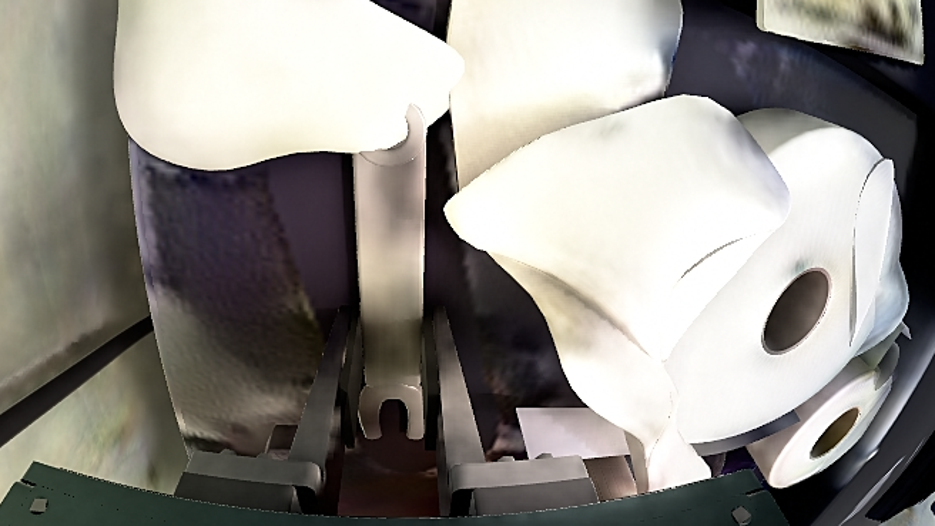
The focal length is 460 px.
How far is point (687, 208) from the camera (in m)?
0.100
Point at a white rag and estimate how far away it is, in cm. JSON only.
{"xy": [311, 63], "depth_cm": 10.4}
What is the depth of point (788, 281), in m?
0.111
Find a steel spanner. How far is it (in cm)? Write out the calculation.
Location: (399, 358)
Opposite edges: (358, 270), (423, 271)
Span in pixels = sqrt((423 - 358)**2 + (271 - 270)**2) = 65 px
Physical span ~ 1.9 cm
Depth = focal length * physical span / span in pixels = 460 * 1.9 / 65 = 13.4 cm
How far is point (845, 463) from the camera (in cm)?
16.7
